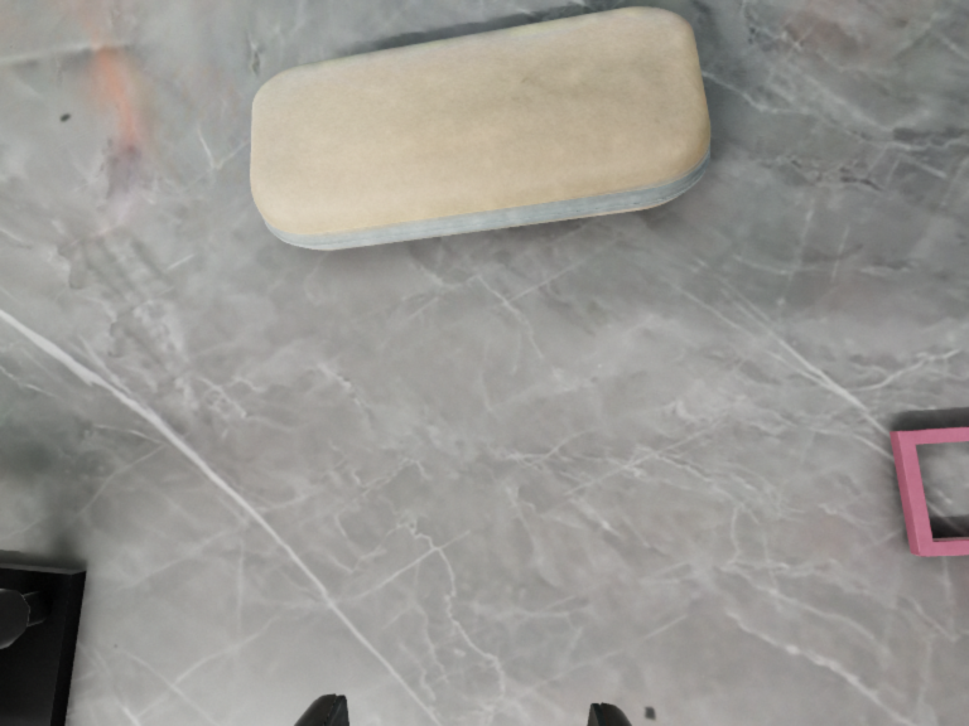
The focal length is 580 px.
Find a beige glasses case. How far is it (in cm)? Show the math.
Pixel: (323, 163)
Edge pixels: (249, 172), (705, 96)
Apparent size = √((705 - 249)² + (172 - 96)²) = 462 px
Real size ≈ 16.5 cm
Depth = focal length × real size / apparent size = 580 × 16.5 / 462 = 20.7 cm
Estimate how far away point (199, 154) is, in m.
0.275
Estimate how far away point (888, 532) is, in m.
0.210
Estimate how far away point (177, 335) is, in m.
0.263
